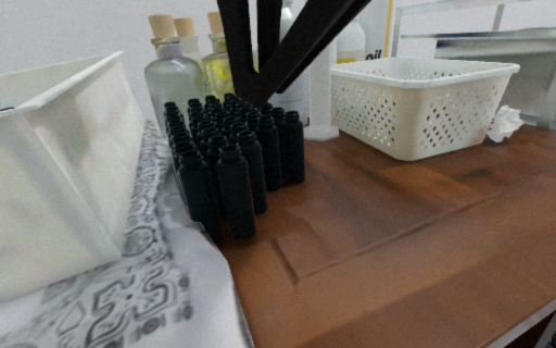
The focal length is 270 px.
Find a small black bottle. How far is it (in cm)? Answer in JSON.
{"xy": [229, 156], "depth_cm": 15.9}
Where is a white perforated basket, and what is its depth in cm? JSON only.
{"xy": [406, 137], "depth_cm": 25.9}
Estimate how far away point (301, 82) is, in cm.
36.0
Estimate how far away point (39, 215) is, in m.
0.128
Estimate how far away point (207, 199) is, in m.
0.168
